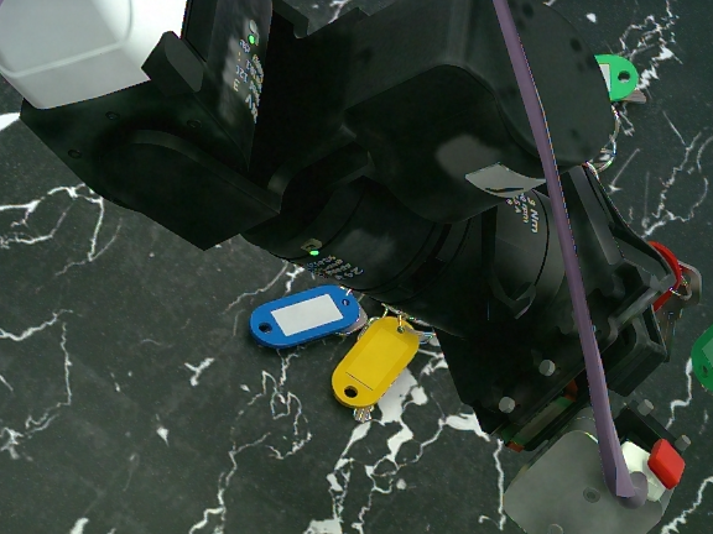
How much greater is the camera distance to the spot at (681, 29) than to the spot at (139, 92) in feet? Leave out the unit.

1.7

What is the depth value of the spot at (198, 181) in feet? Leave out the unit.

3.4

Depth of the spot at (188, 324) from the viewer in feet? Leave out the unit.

4.4

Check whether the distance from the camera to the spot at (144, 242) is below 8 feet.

yep

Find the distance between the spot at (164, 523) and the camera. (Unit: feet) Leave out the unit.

4.2

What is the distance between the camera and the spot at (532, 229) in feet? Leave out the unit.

3.6

